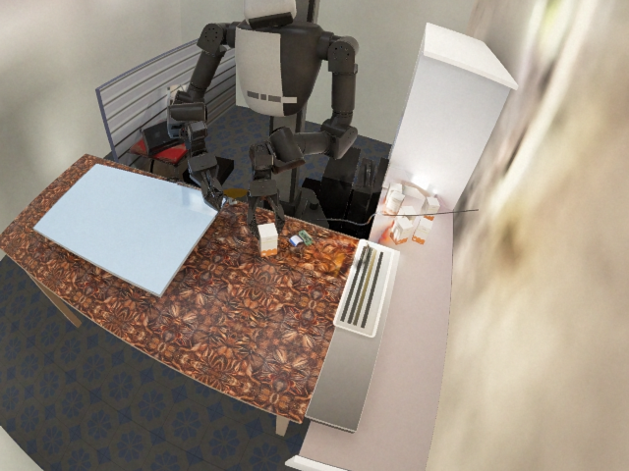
what depth is the red chair at 174,158 at
about 1.84 m
Need the farther of the pale blue flat panel at 148,231 and the bulb box at 420,235 from the camera.
the bulb box
Distance from camera to the spot at pixel 215,233: does it exceed 0.6 m?
yep
is the spot at pixel 118,204 more distant from the lens than the spot at pixel 155,270
yep
In this image, which is closer: the spot at pixel 215,225 or the spot at pixel 212,160?
the spot at pixel 212,160
Looking at this photo, what's the depth of the white tray at 381,279?
about 1.00 m
Is the gap between the camera and the spot at pixel 309,317 smaller than 2 m?
yep
